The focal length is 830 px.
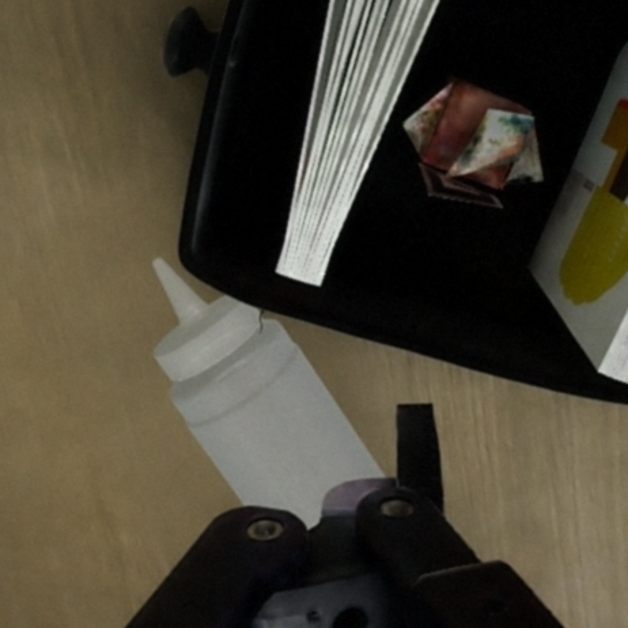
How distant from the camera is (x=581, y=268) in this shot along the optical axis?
0.256 m

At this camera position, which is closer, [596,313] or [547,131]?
[596,313]

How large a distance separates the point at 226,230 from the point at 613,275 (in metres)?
0.147

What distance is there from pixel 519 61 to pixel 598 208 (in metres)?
0.067

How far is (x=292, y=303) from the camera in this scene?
0.868 ft

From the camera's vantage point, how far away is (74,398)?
1.157 ft

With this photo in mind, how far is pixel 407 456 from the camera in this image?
140mm

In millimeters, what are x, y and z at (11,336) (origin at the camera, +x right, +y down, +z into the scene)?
(-122, 9, 345)

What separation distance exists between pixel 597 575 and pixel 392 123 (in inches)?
8.63

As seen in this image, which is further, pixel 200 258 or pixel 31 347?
pixel 31 347

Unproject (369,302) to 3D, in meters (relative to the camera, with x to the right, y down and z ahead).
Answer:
(0.019, -0.004, 0.293)

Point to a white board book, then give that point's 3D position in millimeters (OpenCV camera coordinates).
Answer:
(413,15), at (24, -70, 192)

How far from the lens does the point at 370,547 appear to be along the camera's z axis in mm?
114

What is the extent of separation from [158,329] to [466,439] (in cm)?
13.5

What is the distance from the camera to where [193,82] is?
1.007ft

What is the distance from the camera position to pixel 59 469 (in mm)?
364

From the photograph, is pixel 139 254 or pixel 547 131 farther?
pixel 139 254

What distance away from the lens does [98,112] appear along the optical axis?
31.3 cm
